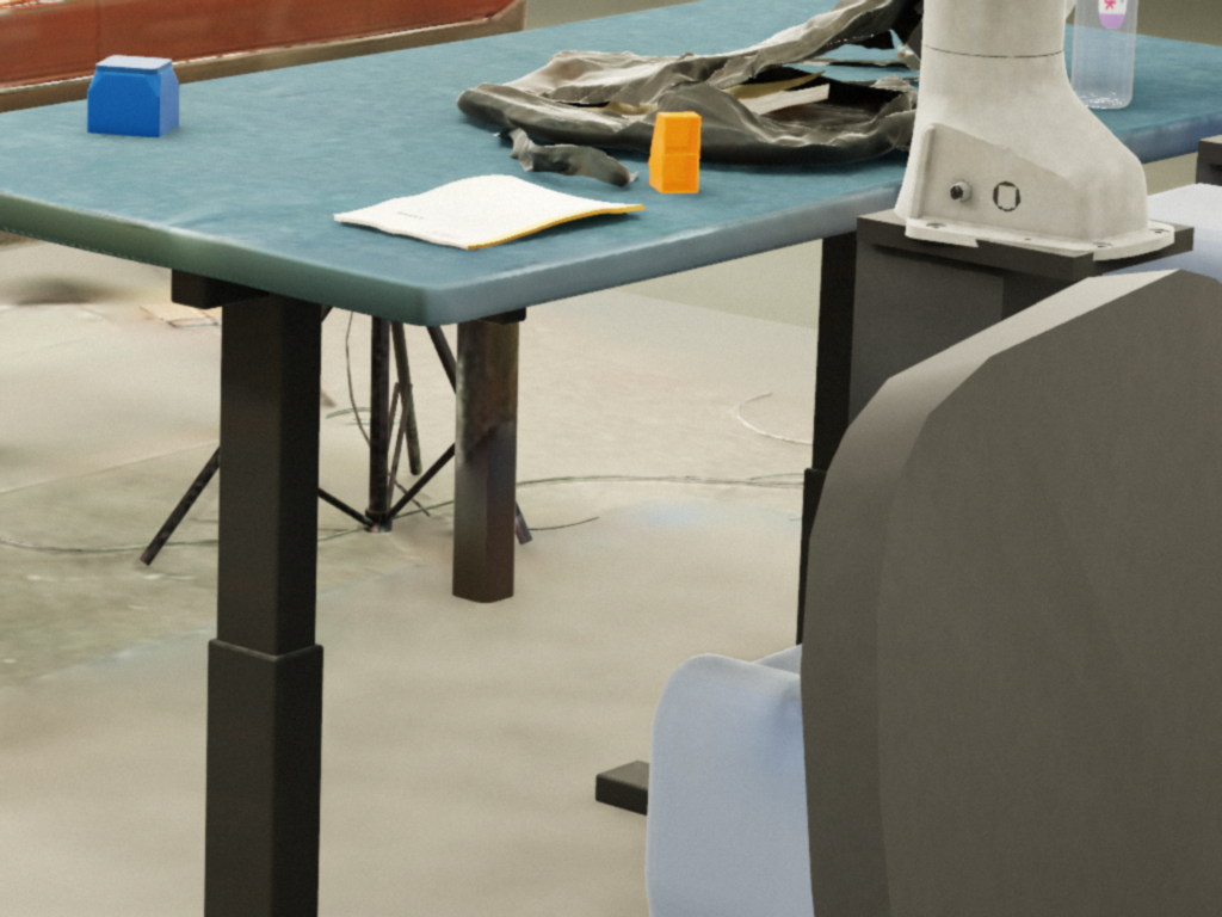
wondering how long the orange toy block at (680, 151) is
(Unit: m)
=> Somewhere around 0.07 m.
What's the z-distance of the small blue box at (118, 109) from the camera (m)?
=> Somewhere near 3.95 m.
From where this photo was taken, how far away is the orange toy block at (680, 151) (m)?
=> The orange toy block at (680, 151) sits about 3.80 m away.
